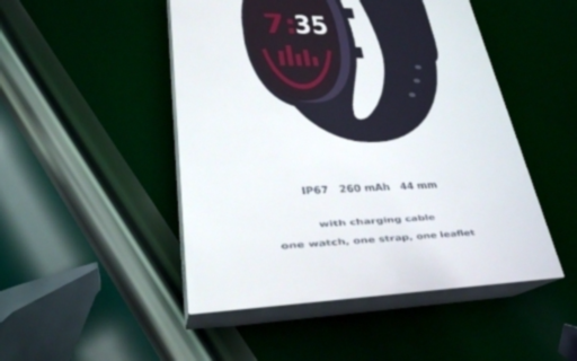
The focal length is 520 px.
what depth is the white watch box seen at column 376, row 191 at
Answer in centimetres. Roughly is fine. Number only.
14
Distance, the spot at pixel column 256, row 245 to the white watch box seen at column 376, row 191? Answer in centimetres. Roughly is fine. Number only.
4
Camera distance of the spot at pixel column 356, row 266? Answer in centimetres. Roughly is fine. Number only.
13
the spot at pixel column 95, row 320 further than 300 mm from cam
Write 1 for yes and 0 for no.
0
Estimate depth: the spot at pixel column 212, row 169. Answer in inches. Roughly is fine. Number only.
5
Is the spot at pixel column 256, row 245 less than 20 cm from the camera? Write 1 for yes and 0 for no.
1
